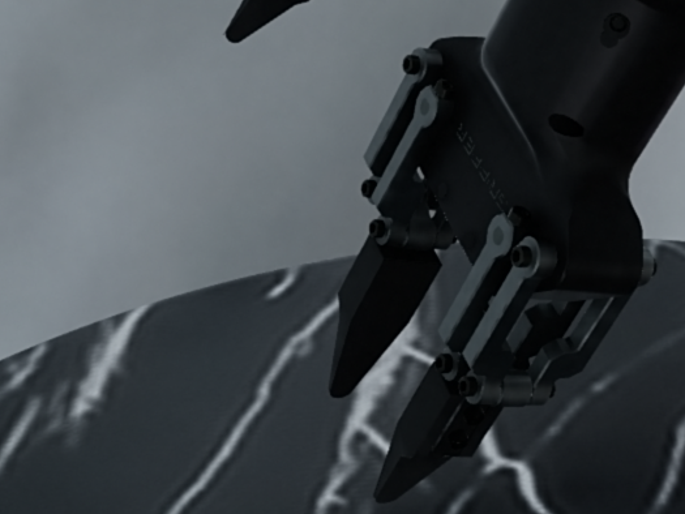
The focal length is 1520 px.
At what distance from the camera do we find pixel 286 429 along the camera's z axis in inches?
26.36

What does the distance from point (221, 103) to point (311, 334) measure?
1.111 feet

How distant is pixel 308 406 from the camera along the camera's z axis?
0.680 m

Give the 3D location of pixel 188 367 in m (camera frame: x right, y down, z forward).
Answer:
(-0.072, 0.052, 0.717)

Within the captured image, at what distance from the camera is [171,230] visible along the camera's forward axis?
1.042m

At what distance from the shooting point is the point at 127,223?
3.341ft

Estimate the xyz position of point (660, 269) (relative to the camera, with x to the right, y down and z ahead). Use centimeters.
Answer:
(15.2, 0.6, 72.3)

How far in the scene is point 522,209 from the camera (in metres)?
0.376

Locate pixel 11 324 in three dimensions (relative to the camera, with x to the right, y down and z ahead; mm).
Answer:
(-215, 44, 996)

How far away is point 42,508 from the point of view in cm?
65.2

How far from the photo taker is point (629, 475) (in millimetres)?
613

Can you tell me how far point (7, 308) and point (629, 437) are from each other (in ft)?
1.616

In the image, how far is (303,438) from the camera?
663mm

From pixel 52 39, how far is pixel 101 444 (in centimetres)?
33.9

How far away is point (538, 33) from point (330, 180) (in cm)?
74.9

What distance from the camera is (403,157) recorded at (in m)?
0.420
